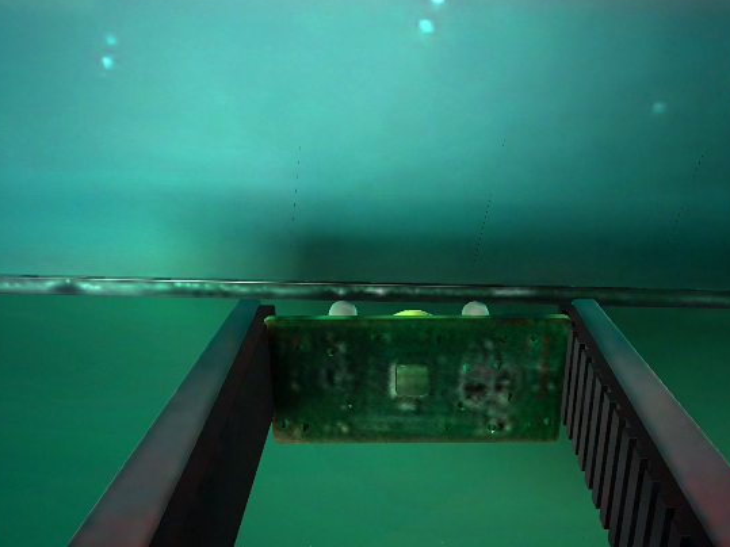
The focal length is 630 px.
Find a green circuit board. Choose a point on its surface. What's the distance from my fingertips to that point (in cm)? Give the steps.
Where the fingertips would meet: pixel (415, 336), depth ≈ 13.2 cm
Green circuit board: pixel (412, 362), depth ≈ 12.0 cm
Forward = object depth − fingertip depth = 12.0 − 13.2 = -1.2 cm
Right of the fingertips ≈ -0.1 cm
Down from the fingertips ≈ 0.3 cm
Total distance = √(forward² + right² + down²) = √((-1.2)² + (-0.1)² + 0.3²) = 1.2 cm
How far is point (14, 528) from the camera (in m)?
0.225
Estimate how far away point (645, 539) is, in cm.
8.1
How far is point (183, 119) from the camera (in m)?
0.153
